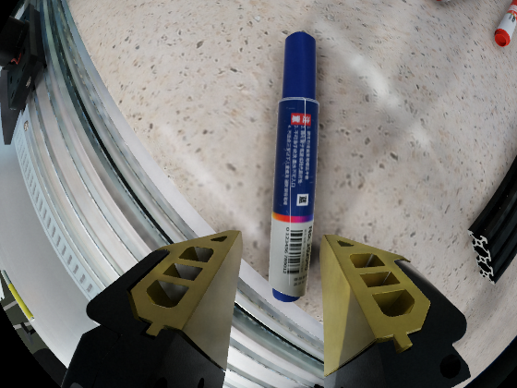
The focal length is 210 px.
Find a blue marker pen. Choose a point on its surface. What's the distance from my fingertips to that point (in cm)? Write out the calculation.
Where the fingertips would meet: pixel (281, 241), depth ≈ 9.5 cm
Blue marker pen: pixel (283, 279), depth ≈ 8.8 cm
Forward = object depth - fingertip depth = 8.8 - 9.5 = -0.7 cm
Right of the fingertips ≈ 0.1 cm
Down from the fingertips ≈ 1.6 cm
Straight-line distance = √(forward² + right² + down²) = √((-0.7)² + 0.1² + 1.6²) = 1.7 cm
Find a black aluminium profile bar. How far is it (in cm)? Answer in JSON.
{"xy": [489, 234], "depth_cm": 8.3}
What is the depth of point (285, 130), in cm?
8.6
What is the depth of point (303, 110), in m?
0.084
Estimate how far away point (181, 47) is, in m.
0.102
